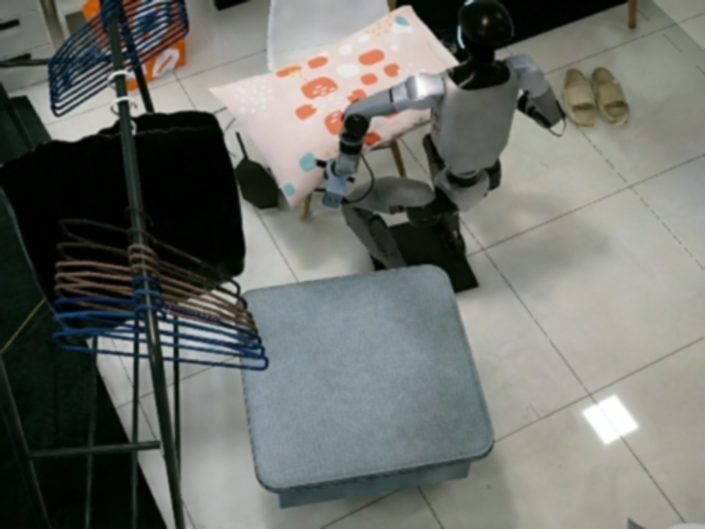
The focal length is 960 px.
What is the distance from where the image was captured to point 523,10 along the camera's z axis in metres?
3.885

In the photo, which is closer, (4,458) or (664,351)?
(4,458)

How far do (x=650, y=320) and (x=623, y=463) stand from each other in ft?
1.684

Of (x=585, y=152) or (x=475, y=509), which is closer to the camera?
(x=475, y=509)

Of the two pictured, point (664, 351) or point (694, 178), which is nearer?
point (664, 351)

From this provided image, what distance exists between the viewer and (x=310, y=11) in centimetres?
304.7

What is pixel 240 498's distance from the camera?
2.684 metres

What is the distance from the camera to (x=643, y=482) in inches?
107.31

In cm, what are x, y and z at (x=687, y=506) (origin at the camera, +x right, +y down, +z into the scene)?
(93.5, 67.4, 268.7)

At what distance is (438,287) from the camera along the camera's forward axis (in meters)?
2.644

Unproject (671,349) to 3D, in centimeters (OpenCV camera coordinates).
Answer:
(98.7, 26.2, 298.2)

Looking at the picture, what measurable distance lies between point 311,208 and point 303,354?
34.93 inches

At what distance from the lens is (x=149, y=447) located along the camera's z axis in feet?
5.877

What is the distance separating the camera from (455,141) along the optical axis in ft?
8.085

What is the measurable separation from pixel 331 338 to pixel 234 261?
38.4cm

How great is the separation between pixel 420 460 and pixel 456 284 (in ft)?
2.857

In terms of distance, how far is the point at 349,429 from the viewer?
7.834ft
